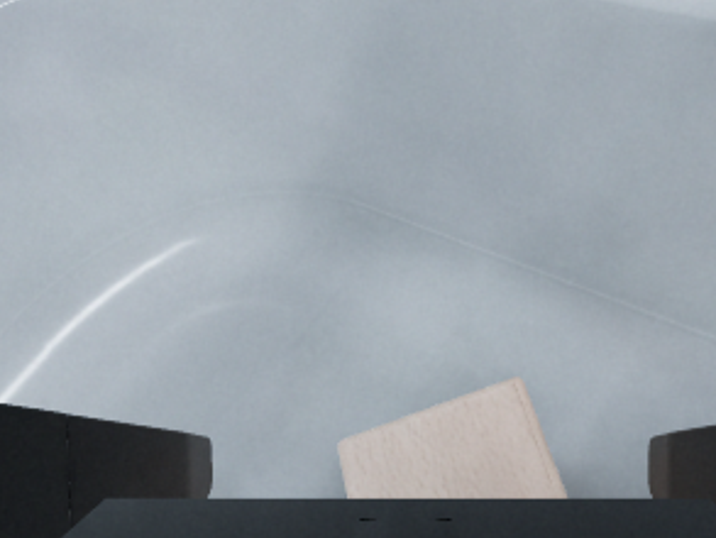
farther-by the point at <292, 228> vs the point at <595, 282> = 6.8cm
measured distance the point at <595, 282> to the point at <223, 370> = 12.3cm
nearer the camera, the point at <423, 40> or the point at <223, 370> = the point at <423, 40>
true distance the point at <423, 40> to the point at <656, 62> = 6.4cm
